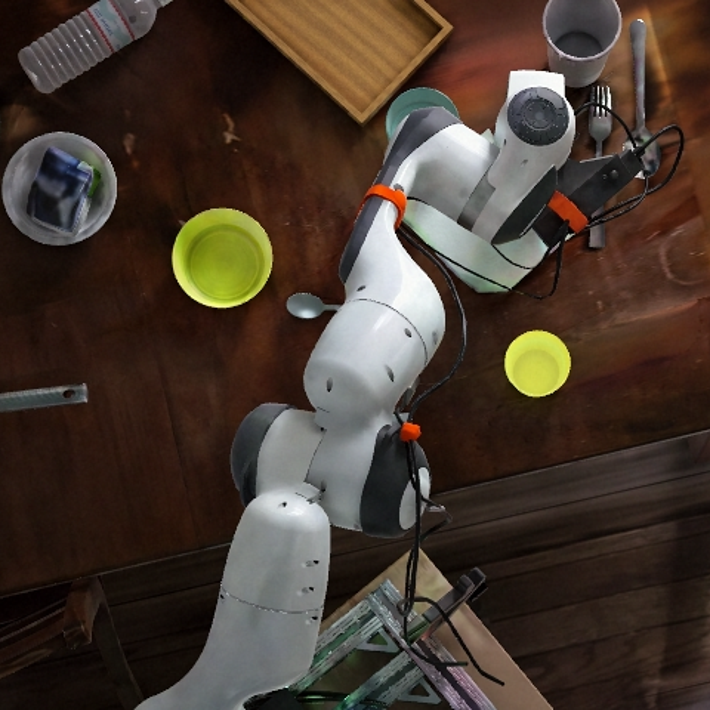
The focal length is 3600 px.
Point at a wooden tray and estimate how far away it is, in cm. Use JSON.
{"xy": [318, 77], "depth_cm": 430.6}
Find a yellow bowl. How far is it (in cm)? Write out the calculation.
Location: (212, 250)
Edges: (171, 258), (271, 258)
Apparent span = 271 − 171 = 100 px
Physical span ≈ 11.9 cm
Distance = focal length × physical span / apparent span = 3600 × 11.9 / 100 = 428.4 cm
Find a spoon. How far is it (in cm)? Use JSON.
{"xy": [638, 51], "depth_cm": 432.4}
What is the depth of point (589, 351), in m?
4.278
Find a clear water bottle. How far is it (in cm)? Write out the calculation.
Location: (102, 24)
Edges: (78, 14), (105, 57)
Apparent span = √((105 − 78)² + (57 − 14)²) = 51 px
Physical span ≈ 6.0 cm
Distance = focal length × physical span / apparent span = 3600 × 6.0 / 51 = 423.5 cm
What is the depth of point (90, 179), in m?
4.258
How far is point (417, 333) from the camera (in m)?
3.803
